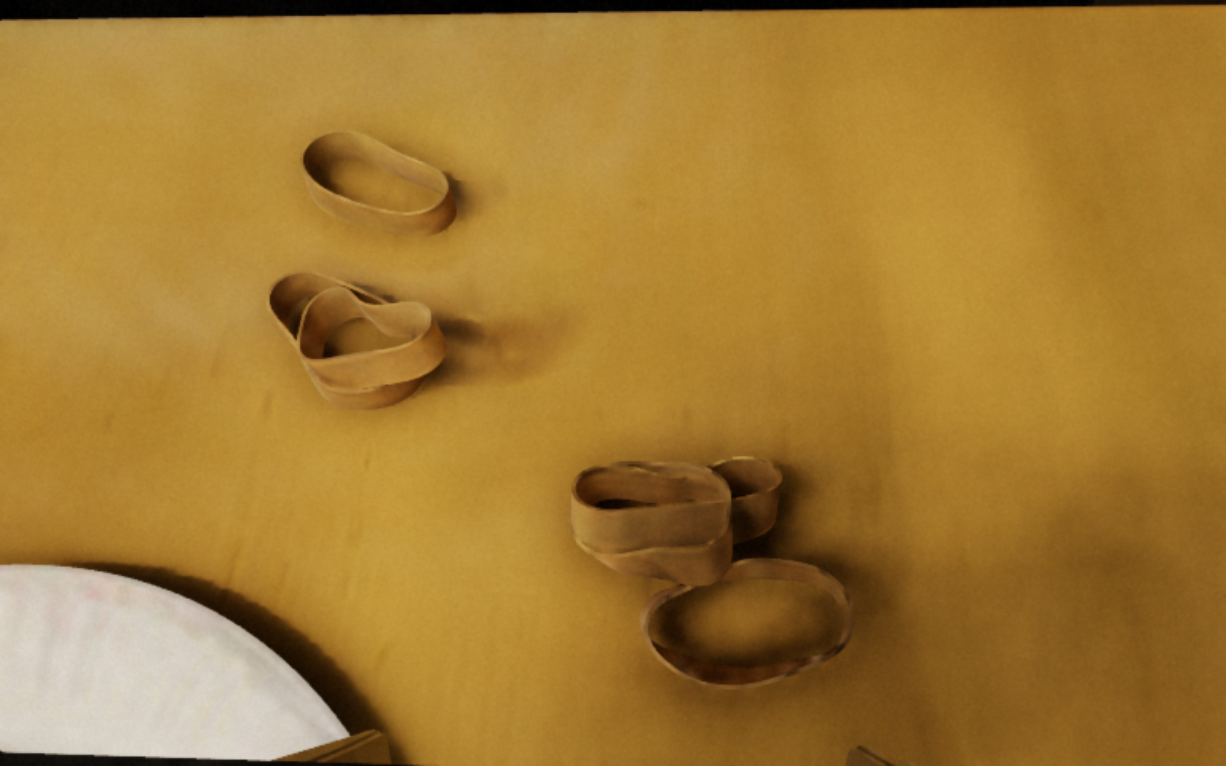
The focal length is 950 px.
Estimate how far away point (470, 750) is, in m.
0.220
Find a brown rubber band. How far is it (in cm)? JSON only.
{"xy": [399, 165], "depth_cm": 30.2}
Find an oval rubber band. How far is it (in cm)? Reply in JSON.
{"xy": [730, 675], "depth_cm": 22.0}
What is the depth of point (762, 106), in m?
0.323
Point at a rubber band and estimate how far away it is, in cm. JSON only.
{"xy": [701, 557], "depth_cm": 21.5}
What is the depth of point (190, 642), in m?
0.220
